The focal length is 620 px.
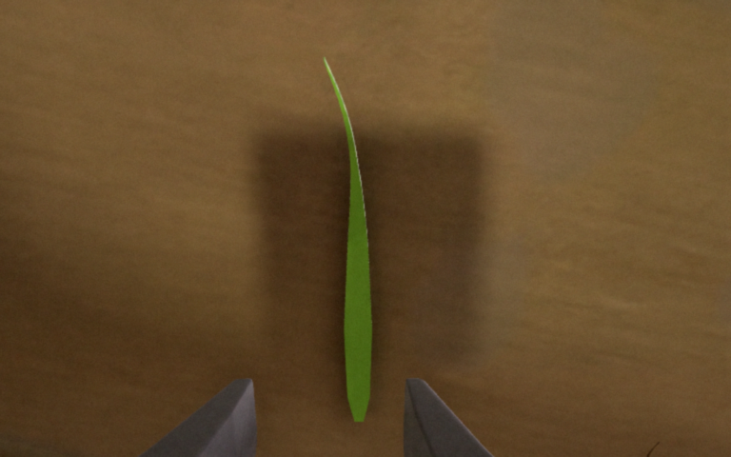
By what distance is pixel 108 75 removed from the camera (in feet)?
0.37

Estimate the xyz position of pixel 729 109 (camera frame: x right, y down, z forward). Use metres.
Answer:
(0.068, -0.022, 0.117)

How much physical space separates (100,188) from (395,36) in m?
0.06

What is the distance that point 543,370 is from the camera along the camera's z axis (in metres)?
0.14

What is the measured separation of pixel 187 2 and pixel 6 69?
3.6 cm

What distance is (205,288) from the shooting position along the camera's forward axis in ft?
0.43

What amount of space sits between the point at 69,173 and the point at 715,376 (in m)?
0.15

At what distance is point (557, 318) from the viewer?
136 mm

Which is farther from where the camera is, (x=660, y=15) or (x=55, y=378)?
(x=55, y=378)

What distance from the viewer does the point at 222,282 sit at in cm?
13.1

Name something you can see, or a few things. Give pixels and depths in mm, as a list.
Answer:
- green scrap (353,335): 134 mm

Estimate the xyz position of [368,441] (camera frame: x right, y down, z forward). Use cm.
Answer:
(0.1, 5.1, 15.0)

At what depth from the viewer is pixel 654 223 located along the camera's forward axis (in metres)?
0.13

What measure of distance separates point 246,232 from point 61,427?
0.226 feet

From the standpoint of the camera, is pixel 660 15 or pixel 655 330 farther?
pixel 655 330

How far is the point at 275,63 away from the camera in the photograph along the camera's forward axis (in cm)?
11.3

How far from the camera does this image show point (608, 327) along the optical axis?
0.450 ft
